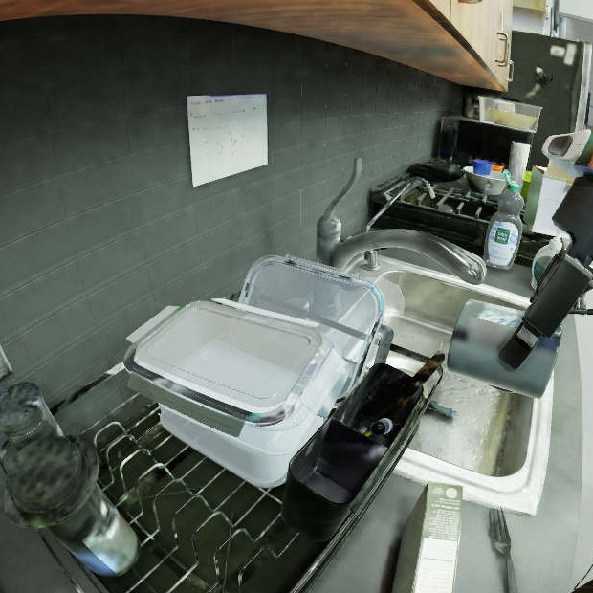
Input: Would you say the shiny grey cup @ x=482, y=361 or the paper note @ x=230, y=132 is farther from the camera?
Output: paper note
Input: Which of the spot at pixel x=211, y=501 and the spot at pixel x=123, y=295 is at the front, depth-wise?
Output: spot at pixel x=211, y=501
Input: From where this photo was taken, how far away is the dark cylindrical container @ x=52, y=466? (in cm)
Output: 21.9
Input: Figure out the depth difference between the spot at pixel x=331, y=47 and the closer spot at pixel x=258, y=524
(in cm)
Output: 33.4
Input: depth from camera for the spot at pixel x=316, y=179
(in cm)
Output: 79.0
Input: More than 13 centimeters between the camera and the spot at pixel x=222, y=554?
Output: Yes
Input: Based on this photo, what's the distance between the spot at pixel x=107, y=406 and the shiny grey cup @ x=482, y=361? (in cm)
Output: 47.0
